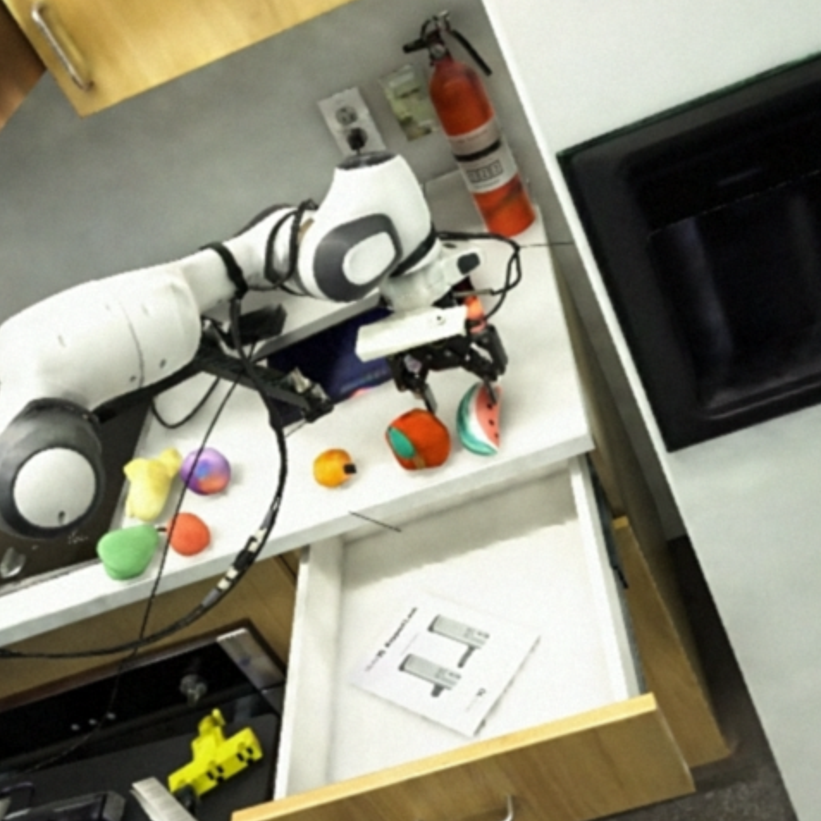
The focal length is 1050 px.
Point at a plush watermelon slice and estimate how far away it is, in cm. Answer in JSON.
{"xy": [469, 413], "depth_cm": 131.0}
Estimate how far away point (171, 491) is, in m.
1.52
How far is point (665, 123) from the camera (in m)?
0.88
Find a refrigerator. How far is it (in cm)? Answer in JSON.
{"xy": [771, 415], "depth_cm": 106.3}
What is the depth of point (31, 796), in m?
1.35
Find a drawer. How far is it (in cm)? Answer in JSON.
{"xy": [587, 680], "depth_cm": 119.5}
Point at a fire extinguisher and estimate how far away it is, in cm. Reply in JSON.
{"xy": [486, 141], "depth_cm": 160.5}
